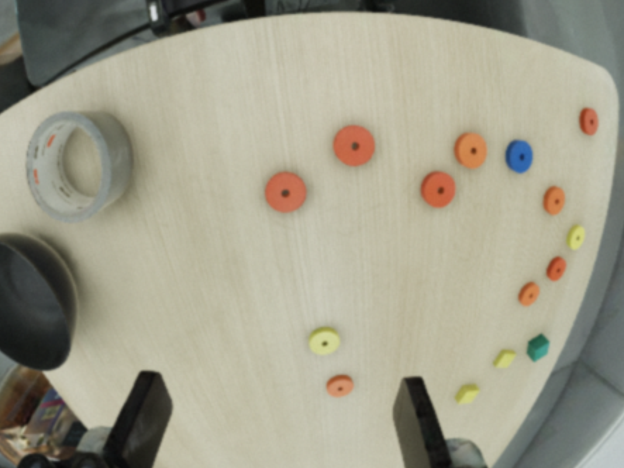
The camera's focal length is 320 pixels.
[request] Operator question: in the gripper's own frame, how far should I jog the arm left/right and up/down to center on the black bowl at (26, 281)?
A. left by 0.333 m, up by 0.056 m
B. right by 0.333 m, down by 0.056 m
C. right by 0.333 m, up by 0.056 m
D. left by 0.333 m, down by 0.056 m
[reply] D
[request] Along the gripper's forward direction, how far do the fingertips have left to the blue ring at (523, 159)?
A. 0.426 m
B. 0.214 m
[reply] B
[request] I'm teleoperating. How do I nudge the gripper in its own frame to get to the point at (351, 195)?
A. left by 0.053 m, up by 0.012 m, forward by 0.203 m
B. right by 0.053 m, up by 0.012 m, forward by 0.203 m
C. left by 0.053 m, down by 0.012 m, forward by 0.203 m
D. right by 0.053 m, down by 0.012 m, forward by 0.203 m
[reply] B
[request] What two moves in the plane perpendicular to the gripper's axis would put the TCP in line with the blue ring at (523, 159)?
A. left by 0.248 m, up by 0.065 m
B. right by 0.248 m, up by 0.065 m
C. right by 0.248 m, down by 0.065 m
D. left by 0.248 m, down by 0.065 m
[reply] B
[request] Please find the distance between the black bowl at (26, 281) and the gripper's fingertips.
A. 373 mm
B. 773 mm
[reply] A
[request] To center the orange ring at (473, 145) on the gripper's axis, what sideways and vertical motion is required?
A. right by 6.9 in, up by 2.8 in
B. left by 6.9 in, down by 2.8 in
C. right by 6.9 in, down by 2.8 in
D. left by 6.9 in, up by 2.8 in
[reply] A
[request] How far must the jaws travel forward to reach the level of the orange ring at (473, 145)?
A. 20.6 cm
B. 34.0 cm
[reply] A
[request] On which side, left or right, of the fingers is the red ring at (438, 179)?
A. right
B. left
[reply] A
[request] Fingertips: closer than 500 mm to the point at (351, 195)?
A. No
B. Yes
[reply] B
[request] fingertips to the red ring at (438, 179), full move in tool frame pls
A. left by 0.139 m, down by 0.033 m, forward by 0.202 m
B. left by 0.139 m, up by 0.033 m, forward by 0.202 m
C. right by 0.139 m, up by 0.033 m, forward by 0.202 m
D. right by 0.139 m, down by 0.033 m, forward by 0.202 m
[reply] C
